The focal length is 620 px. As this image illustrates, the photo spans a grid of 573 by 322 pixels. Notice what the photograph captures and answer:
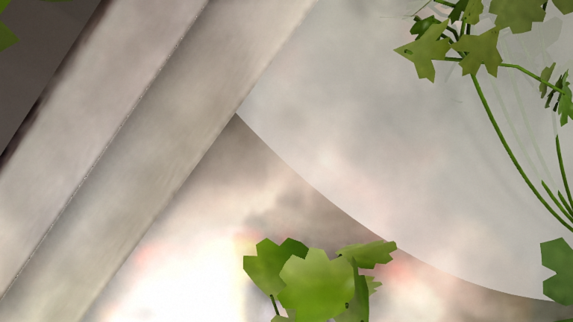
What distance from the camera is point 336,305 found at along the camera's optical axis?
6.18 inches

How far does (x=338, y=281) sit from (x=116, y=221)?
0.056 m

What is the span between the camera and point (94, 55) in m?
0.116

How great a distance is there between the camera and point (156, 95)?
5.14 inches

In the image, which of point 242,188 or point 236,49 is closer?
point 236,49

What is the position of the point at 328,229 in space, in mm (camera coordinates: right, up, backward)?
(12, -19, -173)

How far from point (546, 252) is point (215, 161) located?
0.082 meters

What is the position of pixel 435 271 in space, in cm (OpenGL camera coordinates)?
(4.4, -3.3, -18.4)

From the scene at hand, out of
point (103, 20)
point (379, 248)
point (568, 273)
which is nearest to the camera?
point (103, 20)

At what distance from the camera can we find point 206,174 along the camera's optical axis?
16.1cm

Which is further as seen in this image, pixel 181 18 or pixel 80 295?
pixel 80 295

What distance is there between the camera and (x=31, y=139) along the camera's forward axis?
120 millimetres

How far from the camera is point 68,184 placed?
124mm

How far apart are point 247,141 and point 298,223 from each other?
1.12 inches

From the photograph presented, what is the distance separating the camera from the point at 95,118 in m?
0.120

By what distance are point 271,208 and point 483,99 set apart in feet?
0.202

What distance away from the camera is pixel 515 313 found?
19.5 centimetres
